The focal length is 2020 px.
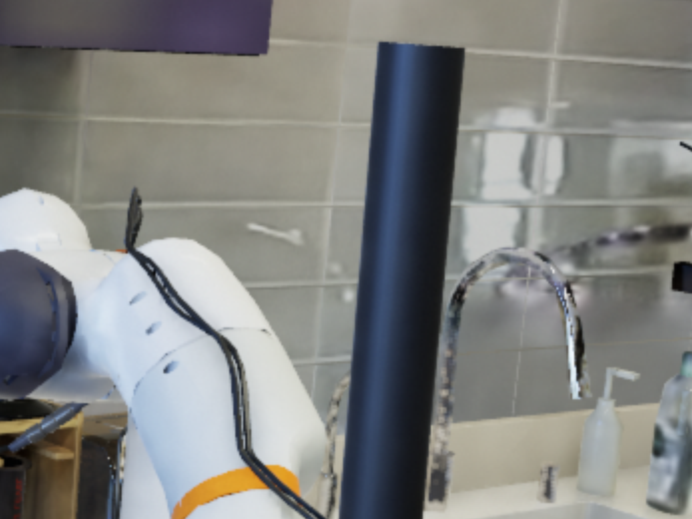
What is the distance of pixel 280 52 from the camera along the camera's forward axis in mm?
2519

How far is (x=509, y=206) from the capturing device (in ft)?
9.399

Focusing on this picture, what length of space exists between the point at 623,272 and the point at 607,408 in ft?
0.810

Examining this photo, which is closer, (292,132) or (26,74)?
(26,74)

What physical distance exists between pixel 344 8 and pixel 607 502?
0.818 metres

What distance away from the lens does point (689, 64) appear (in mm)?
3098

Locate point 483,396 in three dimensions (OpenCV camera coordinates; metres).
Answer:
(0.195, 0.195, 2.892)

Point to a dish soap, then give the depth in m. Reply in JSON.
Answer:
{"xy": [667, 480], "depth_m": 2.845}

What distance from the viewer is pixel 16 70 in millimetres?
2248

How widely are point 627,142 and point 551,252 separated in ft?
0.707

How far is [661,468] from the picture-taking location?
285.1 cm

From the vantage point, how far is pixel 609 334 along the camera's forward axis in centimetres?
307.0

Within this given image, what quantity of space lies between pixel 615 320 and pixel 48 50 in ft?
3.732

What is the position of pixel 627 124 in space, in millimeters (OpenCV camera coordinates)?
(412, -197, 3018)

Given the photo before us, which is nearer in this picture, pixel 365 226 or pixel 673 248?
pixel 365 226

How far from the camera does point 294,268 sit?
2594mm

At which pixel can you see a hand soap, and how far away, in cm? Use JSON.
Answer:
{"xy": [601, 474], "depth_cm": 291.6}

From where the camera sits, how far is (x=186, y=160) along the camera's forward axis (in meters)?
2.440

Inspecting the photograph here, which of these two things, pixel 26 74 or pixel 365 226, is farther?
pixel 26 74
